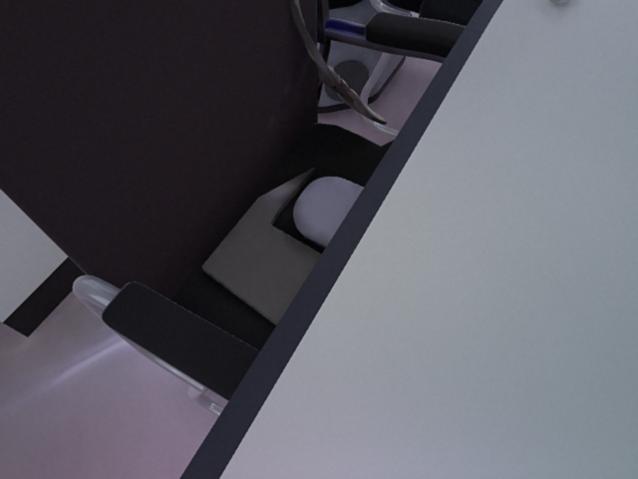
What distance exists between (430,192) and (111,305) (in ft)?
0.92

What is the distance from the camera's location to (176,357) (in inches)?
13.66

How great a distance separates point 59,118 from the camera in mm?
332

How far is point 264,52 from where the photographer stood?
0.55 meters

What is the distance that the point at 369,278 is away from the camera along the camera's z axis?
0.31 metres

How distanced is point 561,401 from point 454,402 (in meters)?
0.07

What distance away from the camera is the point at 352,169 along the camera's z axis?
71.4 cm

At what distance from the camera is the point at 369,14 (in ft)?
4.01

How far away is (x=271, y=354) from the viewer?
28.1 centimetres

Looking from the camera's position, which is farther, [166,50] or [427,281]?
[166,50]

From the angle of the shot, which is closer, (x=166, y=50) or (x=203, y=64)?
(x=166, y=50)

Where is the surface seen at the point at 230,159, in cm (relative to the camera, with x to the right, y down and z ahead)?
(-11.7, -10.6, 58.0)

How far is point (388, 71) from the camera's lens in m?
1.40

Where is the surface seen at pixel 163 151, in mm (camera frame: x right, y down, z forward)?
(-161, -92, 454)

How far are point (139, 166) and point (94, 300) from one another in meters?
0.14

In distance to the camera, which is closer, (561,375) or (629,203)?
(561,375)

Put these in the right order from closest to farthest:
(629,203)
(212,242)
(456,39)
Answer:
(629,203) < (456,39) < (212,242)

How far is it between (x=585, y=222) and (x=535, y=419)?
0.522ft

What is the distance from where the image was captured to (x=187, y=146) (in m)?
0.49

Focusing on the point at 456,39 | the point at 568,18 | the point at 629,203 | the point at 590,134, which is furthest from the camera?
the point at 456,39

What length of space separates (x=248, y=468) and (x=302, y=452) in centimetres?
3.1

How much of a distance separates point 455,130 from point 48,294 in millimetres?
1024

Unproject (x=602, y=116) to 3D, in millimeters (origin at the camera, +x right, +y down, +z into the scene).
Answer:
(255, -110, 392)
